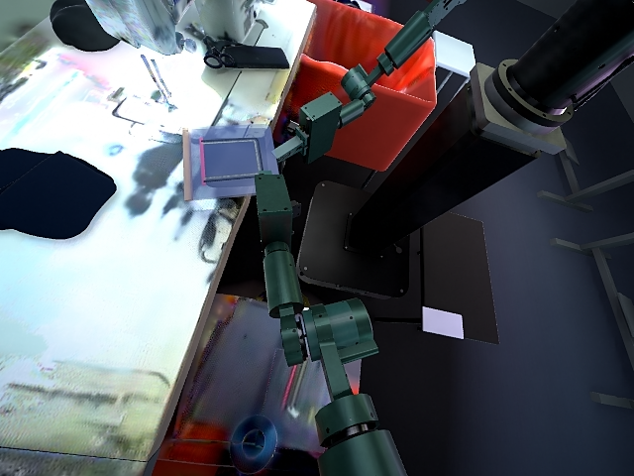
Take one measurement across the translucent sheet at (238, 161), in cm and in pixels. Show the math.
Real span ≈ 19.2 cm
Opposite edges: (183, 164), (276, 160)
Span in the image = sqrt((276 - 183)^2 + (164 - 160)^2) = 93 px
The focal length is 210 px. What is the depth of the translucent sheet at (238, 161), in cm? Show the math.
Distance from the camera = focal length * real span / span in the image = 210 * 19.2 / 93 = 43.4 cm
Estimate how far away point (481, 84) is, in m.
0.346
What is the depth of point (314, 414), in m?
0.587
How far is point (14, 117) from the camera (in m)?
0.410
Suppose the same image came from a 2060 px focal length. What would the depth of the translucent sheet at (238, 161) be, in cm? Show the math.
Distance from the camera = focal length * real span / span in the image = 2060 * 19.2 / 93 = 425.3 cm
